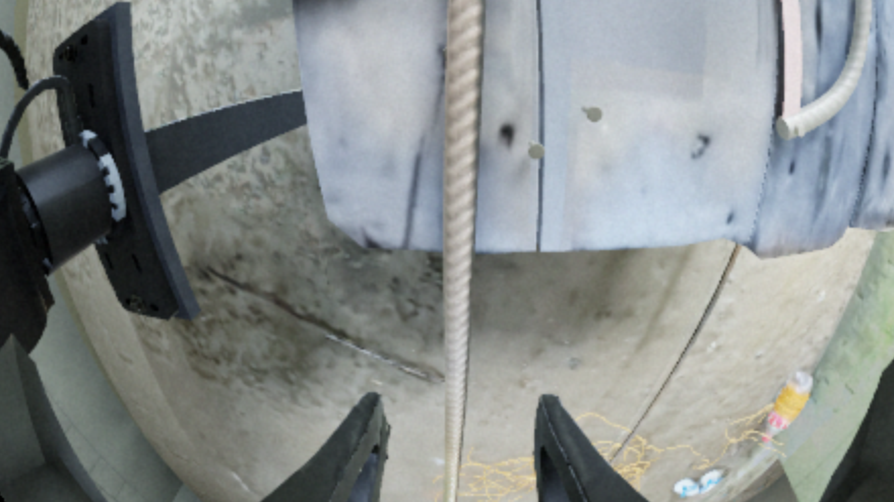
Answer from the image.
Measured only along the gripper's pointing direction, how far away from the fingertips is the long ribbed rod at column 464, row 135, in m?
0.069 metres
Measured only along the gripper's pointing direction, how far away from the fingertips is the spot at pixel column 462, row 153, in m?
0.069 metres
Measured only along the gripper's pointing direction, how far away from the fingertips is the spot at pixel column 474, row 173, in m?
0.071 metres
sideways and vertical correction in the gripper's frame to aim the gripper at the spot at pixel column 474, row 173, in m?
0.004 metres right, then 0.045 metres up
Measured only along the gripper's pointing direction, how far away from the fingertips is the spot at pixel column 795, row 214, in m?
0.076 metres
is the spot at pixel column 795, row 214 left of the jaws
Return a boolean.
False
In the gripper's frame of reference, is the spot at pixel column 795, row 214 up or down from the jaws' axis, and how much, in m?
0.031 metres up
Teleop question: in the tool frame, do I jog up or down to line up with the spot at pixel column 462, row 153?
Up
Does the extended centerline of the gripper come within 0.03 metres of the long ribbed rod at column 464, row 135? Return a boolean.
False
